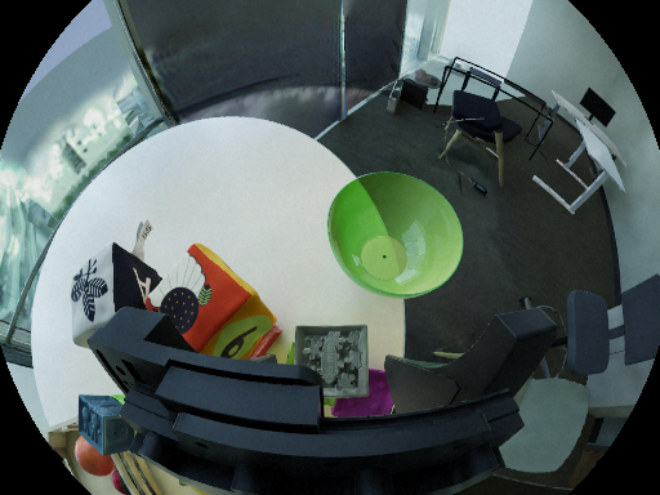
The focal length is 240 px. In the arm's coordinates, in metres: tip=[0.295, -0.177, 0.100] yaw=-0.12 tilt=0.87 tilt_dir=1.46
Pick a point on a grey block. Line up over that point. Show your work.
Grey block: pixel (339, 349)
Where the gripper would land: (331, 361)
Error right in the picture ≈ 0.006 m
Error up in the picture ≈ 0.009 m
Picture right, in the arm's axes = (cos(yaw), sin(yaw)) = (cos(-0.12), sin(-0.12)) = (0.993, -0.120)
Picture up, in the arm's axes = (-sin(yaw), cos(yaw)) = (0.120, 0.993)
Move = error right · picture right + error up · picture up = 0.006 · (0.993, -0.120) + 0.009 · (0.120, 0.993) = (0.007, 0.008) m
New position = tip + move = (0.295, -0.177) + (0.007, 0.008) = (0.302, -0.169) m
Length of the move = √(0.007² + 0.008²) = 0.011 m
Already lined up (within 0.02 m)? 0.011 < 0.02, so yes
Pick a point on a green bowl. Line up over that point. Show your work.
Green bowl: pixel (414, 252)
Where the gripper would land: (331, 361)
Error right in the picture ≈ 0.111 m
Error up in the picture ≈ 0.136 m
Picture right, in the arm's axes = (cos(yaw), sin(yaw)) = (cos(-0.12), sin(-0.12)) = (0.993, -0.120)
Picture up, in the arm's axes = (-sin(yaw), cos(yaw)) = (0.120, 0.993)
Move = error right · picture right + error up · picture up = 0.111 · (0.993, -0.120) + 0.136 · (0.120, 0.993) = (0.127, 0.122) m
New position = tip + move = (0.295, -0.177) + (0.127, 0.122) = (0.422, -0.055) m
Length of the move = √(0.127² + 0.122²) = 0.176 m
Already lined up (within 0.02 m)? 0.176 ≥ 0.02, so no
